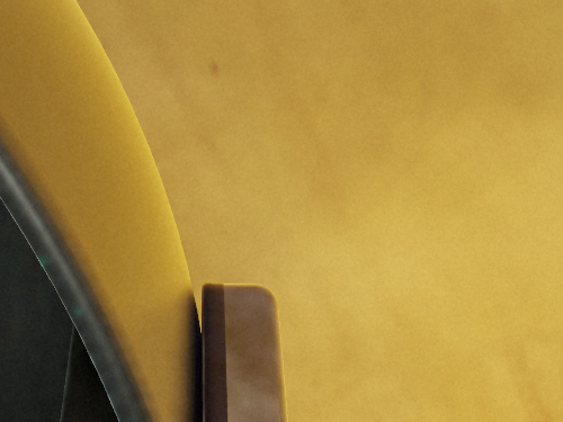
Q: What depth does the camera see pixel column 533, row 402 at? A rough figure will do.
A: 8 in
Q: Please compute the straight-line distance between pixel column 181, row 150 and pixel column 113, row 415. A rough figure will do.
A: 4 in
Q: Could you estimate how far pixel column 528, row 217 is from the camera? A rough figure will do.
A: 8 in
Q: What is the depth value of pixel column 301, row 52? A rough figure will do.
A: 7 in
Q: How far is pixel column 345, row 147 from me, looking through this camera? A rough figure will do.
A: 8 in
Q: What's the depth to pixel column 181, row 150? A rough figure will do.
A: 8 in
Q: Please report the distance between the lens and pixel column 113, row 415. A rough figure will do.
A: 4 in
